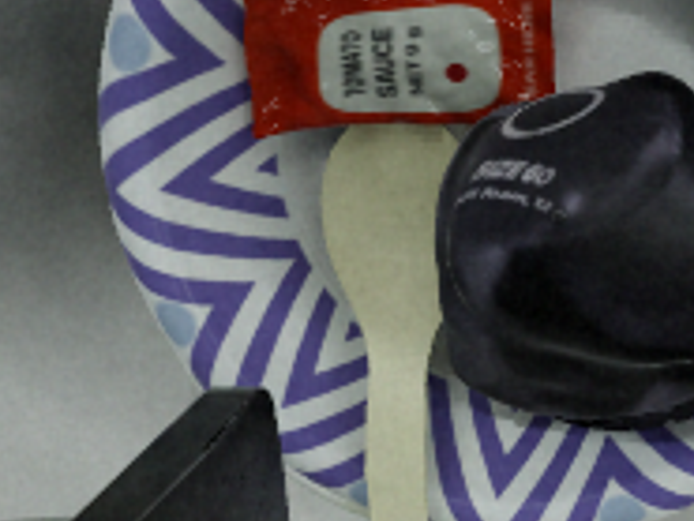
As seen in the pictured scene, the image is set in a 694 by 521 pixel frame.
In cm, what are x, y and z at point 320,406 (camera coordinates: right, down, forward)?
(-0.5, 3.2, 21.6)

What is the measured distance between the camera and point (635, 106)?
0.517 ft

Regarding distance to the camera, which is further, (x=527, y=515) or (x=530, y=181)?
(x=527, y=515)

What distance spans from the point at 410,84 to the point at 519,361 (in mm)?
63

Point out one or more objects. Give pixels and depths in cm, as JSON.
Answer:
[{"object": "spoon", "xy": [362, 211], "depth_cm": 22.2}]

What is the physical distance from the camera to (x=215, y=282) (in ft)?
0.70

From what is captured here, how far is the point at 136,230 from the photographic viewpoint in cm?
20.7

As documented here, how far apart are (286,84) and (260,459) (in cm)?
12.1

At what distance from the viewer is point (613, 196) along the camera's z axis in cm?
15.0

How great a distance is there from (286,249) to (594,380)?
0.08 meters

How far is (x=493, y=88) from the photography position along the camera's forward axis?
0.20m

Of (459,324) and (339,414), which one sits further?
(339,414)

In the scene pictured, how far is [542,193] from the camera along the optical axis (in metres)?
0.16

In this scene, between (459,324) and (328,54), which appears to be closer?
(459,324)

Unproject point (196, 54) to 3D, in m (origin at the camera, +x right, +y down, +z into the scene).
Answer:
(-0.027, -0.039, 0.202)

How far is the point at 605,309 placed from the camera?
15.4 centimetres

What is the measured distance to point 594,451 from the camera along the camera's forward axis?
0.20m

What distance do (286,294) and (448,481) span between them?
0.06 metres
